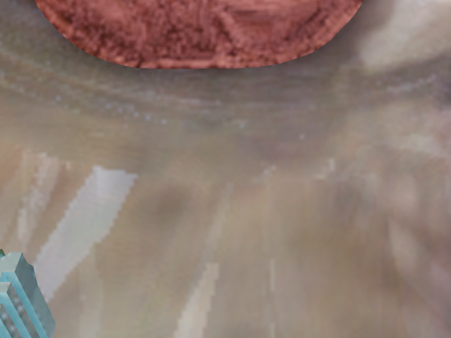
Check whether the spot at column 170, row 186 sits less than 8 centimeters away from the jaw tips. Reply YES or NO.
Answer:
NO
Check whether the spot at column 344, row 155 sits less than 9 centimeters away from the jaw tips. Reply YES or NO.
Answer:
NO
